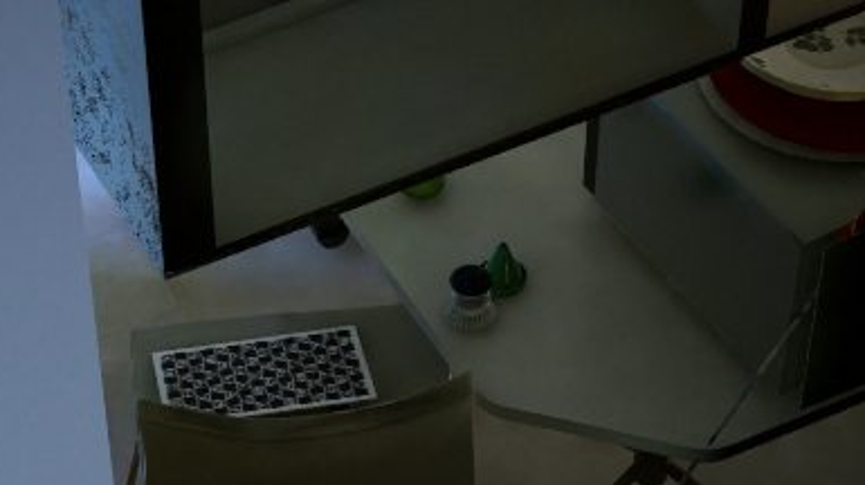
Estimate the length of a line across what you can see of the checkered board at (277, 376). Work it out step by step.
Actual span ≈ 29.8 cm
Edges: (159, 393), (365, 365)
Span in the image = √((365 − 159)² + (393 − 365)²) = 208 px
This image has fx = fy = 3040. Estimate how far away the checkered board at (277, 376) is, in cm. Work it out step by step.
Depth = focal length × actual span / span in the image = 3040 × 29.8 / 208 = 435.5 cm
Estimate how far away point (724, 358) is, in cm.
404.7
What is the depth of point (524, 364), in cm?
406.2
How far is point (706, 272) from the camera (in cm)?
400.1
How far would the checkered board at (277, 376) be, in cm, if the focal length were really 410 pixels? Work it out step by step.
Depth = focal length × actual span / span in the image = 410 × 29.8 / 208 = 58.7 cm
